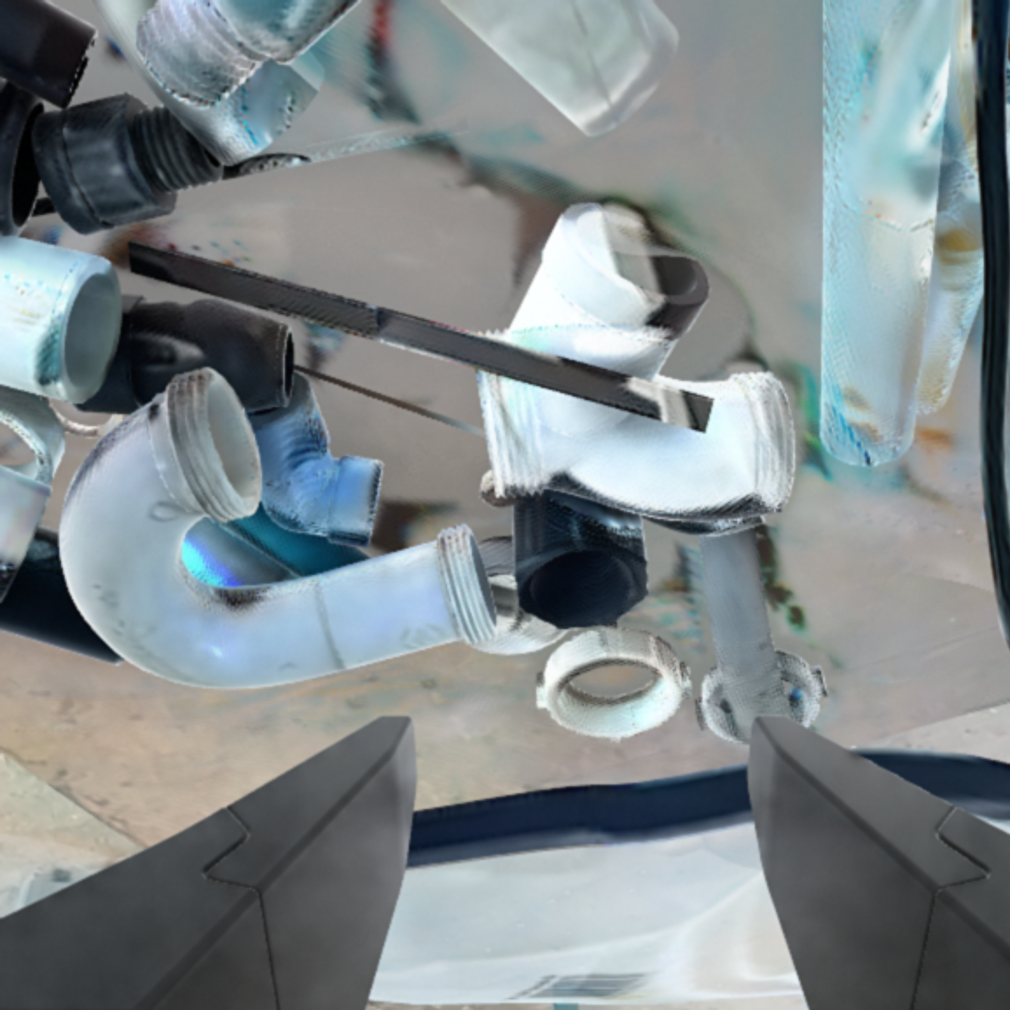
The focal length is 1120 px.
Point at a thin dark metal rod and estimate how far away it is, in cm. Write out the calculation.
Position in the image: (380, 327)
Edge pixels: (129, 254), (709, 415)
Size in pixels = √((709 - 129)² + (415 - 254)²) = 602 px
Physical size ≈ 16.3 cm
Depth = focal length × physical size / size in pixels = 1120 × 16.3 / 602 = 30.3 cm
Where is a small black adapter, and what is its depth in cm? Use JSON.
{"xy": [79, 156], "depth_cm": 26.0}
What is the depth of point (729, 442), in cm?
31.8
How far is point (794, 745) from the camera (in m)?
0.12
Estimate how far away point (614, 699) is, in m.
0.47
